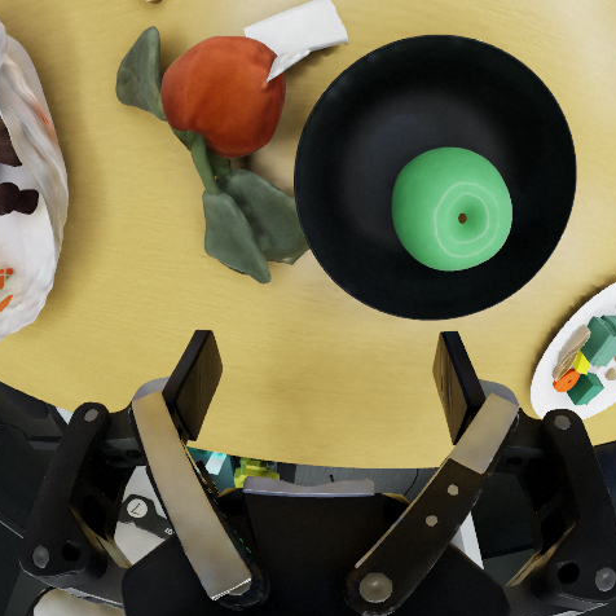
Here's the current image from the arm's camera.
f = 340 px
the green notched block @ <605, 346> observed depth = 25.2 cm.
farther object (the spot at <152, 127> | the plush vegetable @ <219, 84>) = The spot at <152, 127>.
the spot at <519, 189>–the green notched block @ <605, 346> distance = 20.3 cm.
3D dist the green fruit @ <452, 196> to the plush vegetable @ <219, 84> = 13.6 cm.
